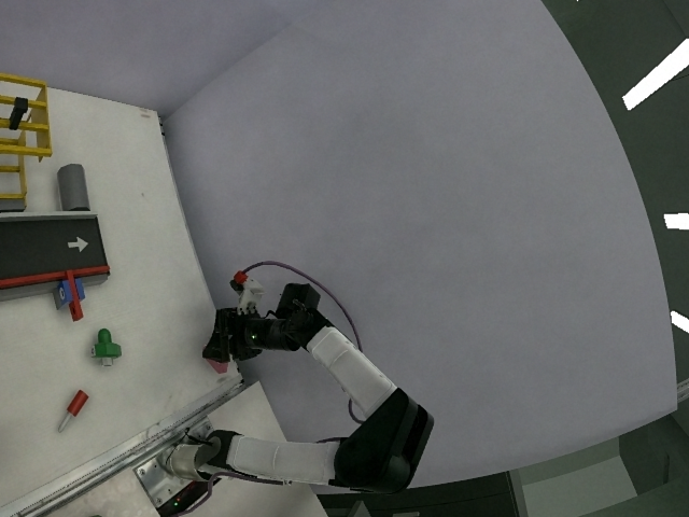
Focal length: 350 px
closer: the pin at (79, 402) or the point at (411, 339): pin at (79, 402)
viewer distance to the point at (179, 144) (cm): 83.2
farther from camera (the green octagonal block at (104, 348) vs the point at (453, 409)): point at (453, 409)
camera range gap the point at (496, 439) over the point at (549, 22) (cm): 12.2
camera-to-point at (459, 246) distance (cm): 61.3
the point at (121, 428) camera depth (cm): 45.9
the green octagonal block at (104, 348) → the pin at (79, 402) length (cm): 9.7
